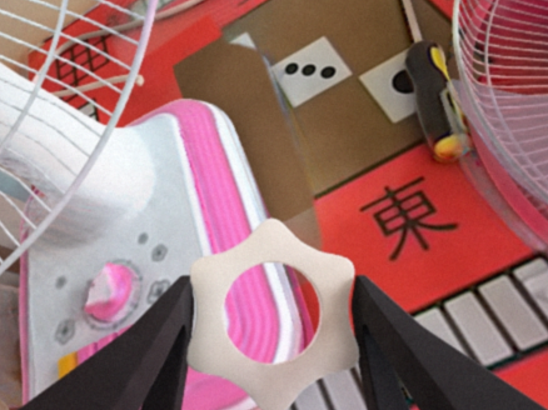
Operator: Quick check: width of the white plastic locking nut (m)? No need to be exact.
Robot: Just about 0.06 m.
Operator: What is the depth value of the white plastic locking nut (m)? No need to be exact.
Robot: Estimated at 0.12 m.
